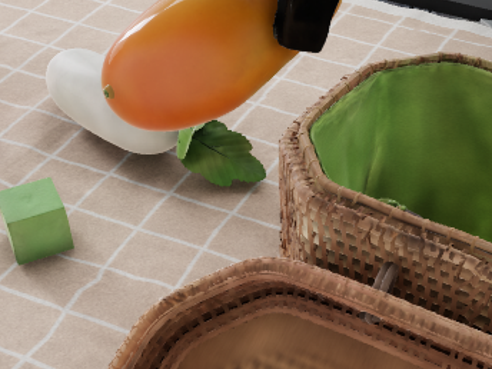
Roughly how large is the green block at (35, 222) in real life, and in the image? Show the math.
Actual size ≈ 4.7 cm
Opposite edges: (24, 184), (46, 257)
Size in the image = sqrt((46 - 24)^2 + (257 - 184)^2) = 76 px
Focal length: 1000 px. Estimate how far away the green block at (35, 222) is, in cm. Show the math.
Distance = focal length * actual size / size in the image = 1000 * 4.7 / 76 = 61.8 cm
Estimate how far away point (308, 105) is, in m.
0.750
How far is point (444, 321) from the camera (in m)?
0.432
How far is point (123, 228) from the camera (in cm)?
63.9
